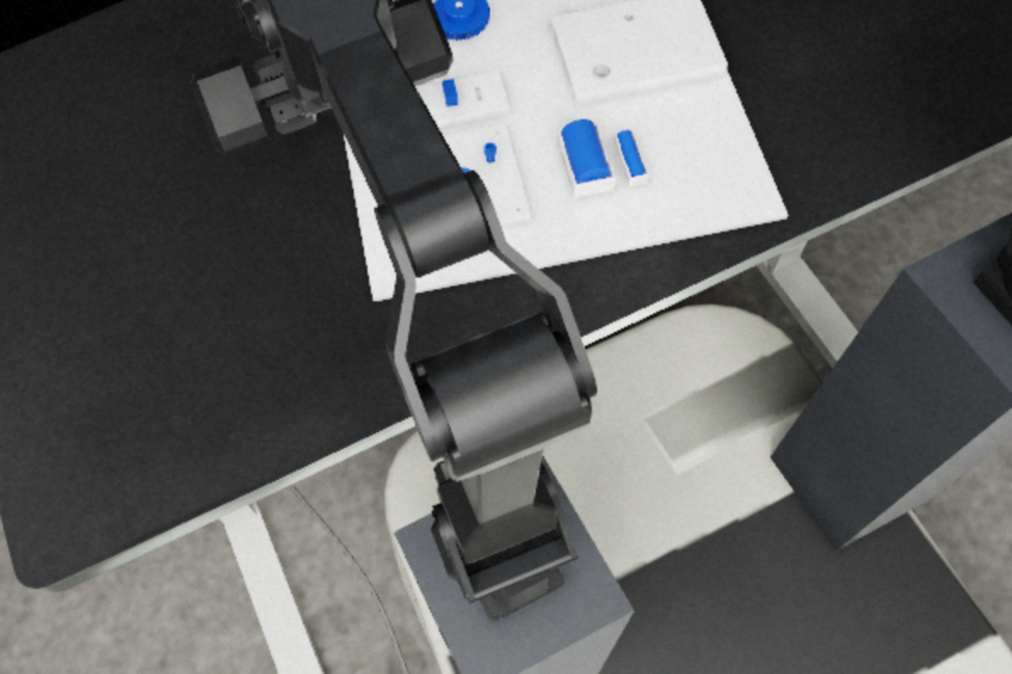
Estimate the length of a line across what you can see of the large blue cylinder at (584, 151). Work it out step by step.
Actual size ≈ 6.1 cm
Edge pixels: (574, 121), (594, 180)
Size in the image = √((594 - 574)² + (180 - 121)²) = 62 px
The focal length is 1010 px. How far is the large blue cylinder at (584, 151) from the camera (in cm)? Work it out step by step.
Depth = focal length × actual size / size in the image = 1010 × 6.1 / 62 = 99.4 cm
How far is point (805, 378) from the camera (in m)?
1.412
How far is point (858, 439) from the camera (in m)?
1.110
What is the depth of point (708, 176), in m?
0.946
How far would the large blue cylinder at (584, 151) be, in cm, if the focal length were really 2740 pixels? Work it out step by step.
Depth = focal length × actual size / size in the image = 2740 × 6.1 / 62 = 269.6 cm
